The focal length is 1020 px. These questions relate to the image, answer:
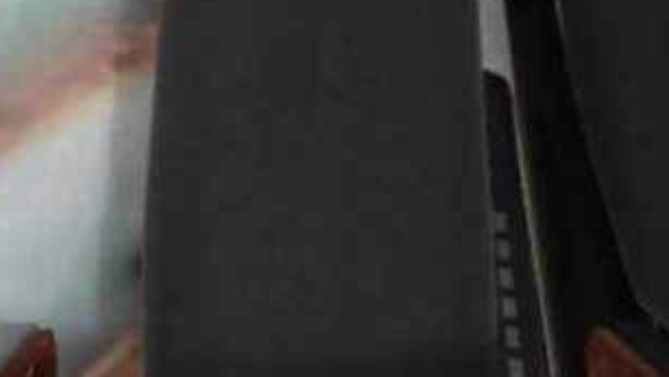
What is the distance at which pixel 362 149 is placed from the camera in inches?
5.57

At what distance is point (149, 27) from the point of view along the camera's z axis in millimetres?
204

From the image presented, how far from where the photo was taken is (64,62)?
19.4 cm

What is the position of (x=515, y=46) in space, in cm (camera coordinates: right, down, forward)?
(3.8, -3.0, 22.0)

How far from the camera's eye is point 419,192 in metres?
0.142

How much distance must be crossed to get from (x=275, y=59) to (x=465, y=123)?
0.100 feet

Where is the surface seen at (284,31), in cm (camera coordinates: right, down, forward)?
(-0.7, -2.3, 15.0)

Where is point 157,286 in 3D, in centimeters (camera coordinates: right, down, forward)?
(-2.5, 1.4, 14.5)

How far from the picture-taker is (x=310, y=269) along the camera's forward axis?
0.437 feet

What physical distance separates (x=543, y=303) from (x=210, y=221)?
83 mm

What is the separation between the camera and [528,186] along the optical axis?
0.208m

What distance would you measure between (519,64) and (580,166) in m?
0.029

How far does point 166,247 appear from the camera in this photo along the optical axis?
14.5cm

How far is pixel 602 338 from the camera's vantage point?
0.130 metres

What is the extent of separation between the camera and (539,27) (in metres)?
0.217
